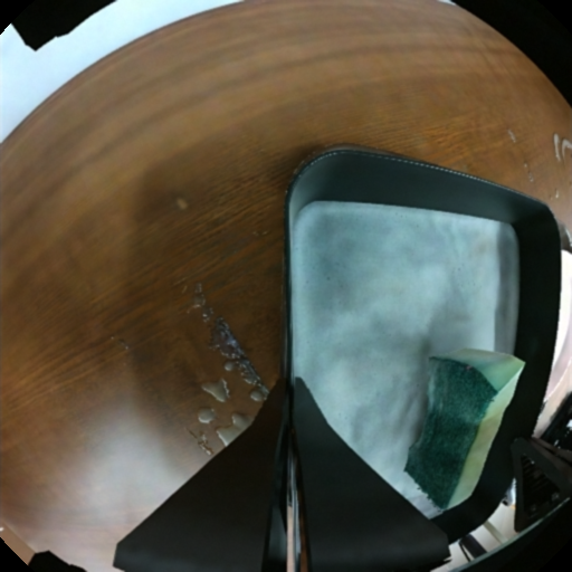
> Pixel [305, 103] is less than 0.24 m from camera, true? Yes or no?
yes
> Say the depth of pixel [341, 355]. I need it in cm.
12.1 cm
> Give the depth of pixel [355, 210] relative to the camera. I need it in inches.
4.6 in
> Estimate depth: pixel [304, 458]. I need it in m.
0.043 m
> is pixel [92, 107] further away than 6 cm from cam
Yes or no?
yes
